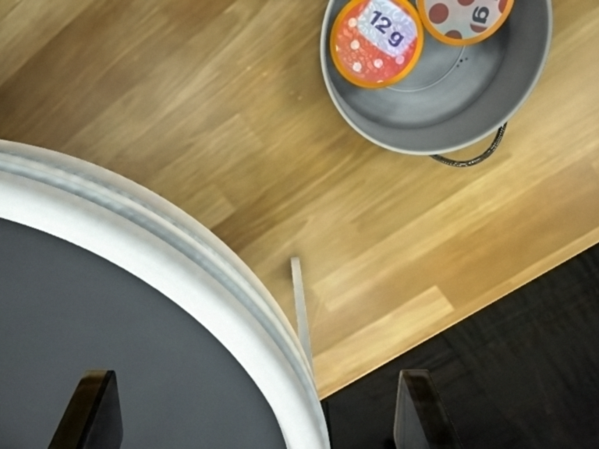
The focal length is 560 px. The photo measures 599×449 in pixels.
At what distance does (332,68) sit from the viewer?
0.35 meters

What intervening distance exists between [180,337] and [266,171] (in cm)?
19.4

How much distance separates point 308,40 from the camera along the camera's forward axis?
1.148 feet

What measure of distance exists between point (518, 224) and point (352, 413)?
43.50 inches

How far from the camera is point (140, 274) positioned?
0.593 feet

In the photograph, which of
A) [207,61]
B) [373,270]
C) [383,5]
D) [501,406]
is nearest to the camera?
[383,5]

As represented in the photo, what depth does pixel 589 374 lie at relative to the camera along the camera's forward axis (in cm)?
137.0

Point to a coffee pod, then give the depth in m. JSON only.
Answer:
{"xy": [366, 57], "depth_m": 0.310}

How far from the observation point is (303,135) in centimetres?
37.3

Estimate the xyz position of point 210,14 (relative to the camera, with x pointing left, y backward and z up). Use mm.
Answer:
(55, -342, 130)

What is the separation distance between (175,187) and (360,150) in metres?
0.13

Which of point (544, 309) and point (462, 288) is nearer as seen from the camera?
point (462, 288)

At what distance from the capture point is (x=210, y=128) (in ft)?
1.21

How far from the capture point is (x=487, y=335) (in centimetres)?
132.0

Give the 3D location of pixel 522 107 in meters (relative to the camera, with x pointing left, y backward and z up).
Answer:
(-0.144, -0.371, 0.076)

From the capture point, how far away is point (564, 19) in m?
0.35

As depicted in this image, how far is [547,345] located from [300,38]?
1211 mm

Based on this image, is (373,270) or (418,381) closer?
(418,381)
